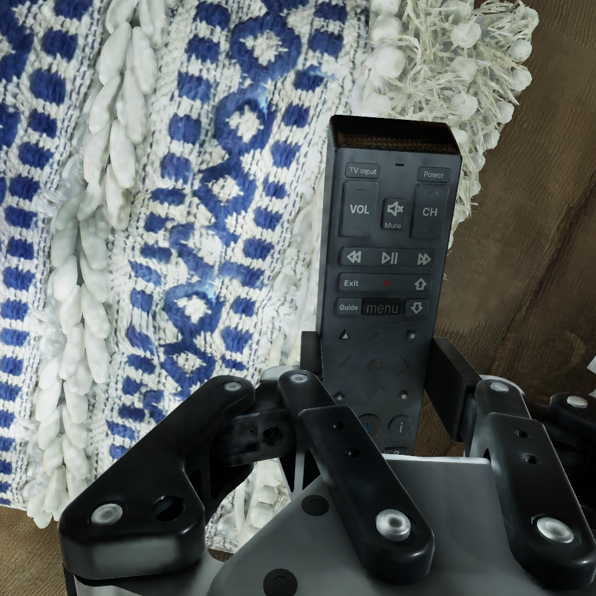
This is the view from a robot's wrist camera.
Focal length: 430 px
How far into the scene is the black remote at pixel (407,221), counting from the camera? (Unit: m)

about 0.147m

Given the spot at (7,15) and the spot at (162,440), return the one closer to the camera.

the spot at (162,440)

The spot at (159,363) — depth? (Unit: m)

about 0.269m

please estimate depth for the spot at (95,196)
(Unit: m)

about 0.238m

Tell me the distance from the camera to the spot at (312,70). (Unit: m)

about 0.238m

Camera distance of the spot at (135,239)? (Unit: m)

about 0.247m

